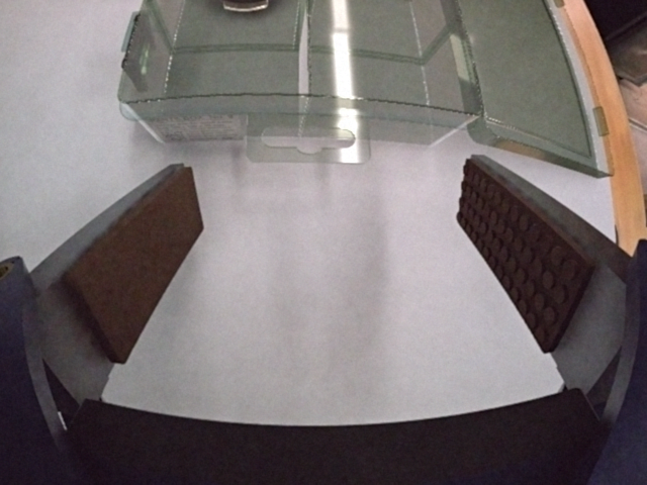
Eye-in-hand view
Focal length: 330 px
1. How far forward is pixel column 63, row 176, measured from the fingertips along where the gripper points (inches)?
approximately 0.8 inches
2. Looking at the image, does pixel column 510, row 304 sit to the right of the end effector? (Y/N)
Y
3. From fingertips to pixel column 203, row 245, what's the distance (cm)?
approximately 6.1 centimeters
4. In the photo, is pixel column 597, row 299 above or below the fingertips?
below
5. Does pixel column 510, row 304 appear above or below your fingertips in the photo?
below
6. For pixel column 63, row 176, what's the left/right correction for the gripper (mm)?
123 millimeters to the left
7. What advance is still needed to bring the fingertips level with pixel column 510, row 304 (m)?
approximately 0.016 meters
